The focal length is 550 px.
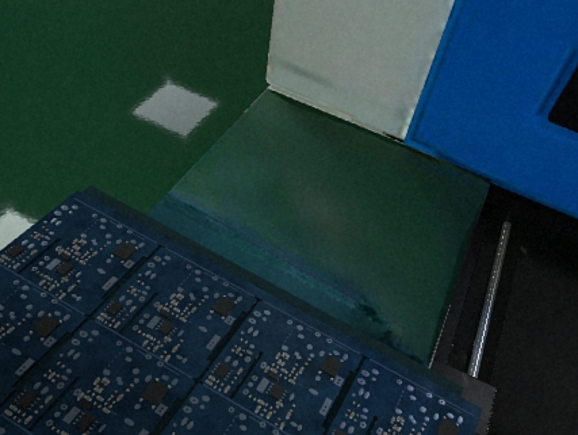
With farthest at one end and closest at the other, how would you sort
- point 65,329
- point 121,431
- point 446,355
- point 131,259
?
point 446,355, point 131,259, point 65,329, point 121,431

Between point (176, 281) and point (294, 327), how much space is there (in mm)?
52

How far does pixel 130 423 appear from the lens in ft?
0.64

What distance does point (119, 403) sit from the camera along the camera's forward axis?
200mm

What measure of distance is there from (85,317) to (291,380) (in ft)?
0.27

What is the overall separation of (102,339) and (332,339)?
8.7cm

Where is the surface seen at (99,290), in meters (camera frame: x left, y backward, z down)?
(0.075, -0.228, 0.029)

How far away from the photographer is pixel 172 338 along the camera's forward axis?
21.8 centimetres

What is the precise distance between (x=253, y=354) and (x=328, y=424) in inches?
1.51

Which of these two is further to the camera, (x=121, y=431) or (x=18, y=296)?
(x=18, y=296)

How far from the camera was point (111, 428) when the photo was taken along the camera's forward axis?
0.636 ft

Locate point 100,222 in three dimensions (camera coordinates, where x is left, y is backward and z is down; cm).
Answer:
(8.1, -25.0, 0.2)

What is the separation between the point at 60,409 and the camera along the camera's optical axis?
0.645 ft

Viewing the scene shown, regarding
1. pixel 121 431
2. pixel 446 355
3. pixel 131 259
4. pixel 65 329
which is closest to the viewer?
pixel 121 431

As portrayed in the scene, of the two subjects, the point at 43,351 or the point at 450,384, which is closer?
the point at 43,351

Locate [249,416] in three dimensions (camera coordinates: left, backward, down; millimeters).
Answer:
(14, -201, 71)

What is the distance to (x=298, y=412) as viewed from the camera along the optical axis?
20.3cm

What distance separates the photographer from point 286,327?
0.741ft

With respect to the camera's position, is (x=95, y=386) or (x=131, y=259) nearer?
(x=95, y=386)

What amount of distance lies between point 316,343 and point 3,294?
0.398 ft

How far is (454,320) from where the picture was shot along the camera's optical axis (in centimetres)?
35.4

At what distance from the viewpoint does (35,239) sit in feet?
0.79

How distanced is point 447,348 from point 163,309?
0.19 meters
